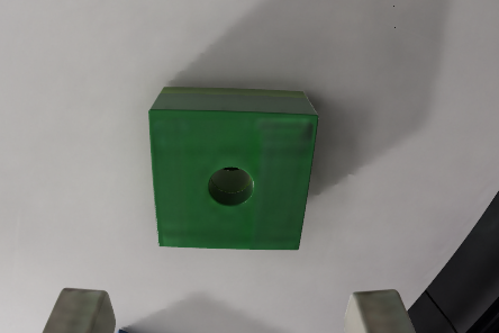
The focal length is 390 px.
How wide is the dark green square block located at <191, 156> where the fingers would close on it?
5.9 cm
